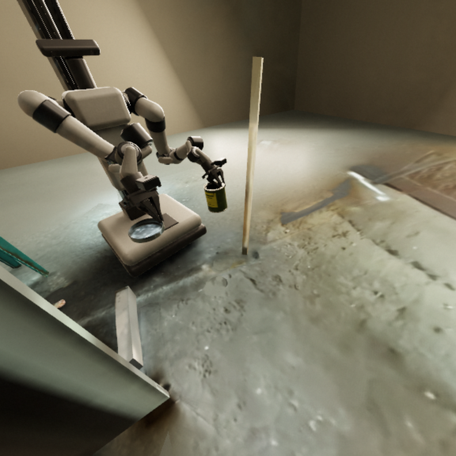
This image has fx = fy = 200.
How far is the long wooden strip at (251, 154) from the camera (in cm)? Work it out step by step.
True size ≈ 88.5 cm
Edges: (244, 254), (258, 57)
Size in the image = √((258 - 244)² + (254 - 57)²) = 197 px
Distance from the camera = focal length · true size / size in the image = 200 · 88.5 / 197 = 89.8 cm
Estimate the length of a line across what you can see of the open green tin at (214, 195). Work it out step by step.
True size ≈ 15.1 cm
Edges: (213, 184), (217, 212)
Size in the image = √((217 - 213)² + (212 - 184)²) = 28 px
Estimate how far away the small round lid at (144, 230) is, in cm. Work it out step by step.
True size ≈ 9.6 cm
Edges: (129, 236), (163, 224)
Size in the image = √((163 - 129)² + (236 - 224)²) = 36 px
Distance from the camera = focal length · true size / size in the image = 200 · 9.6 / 36 = 53.3 cm
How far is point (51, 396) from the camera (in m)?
0.375
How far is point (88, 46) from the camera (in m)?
0.724
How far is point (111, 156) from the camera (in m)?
0.740
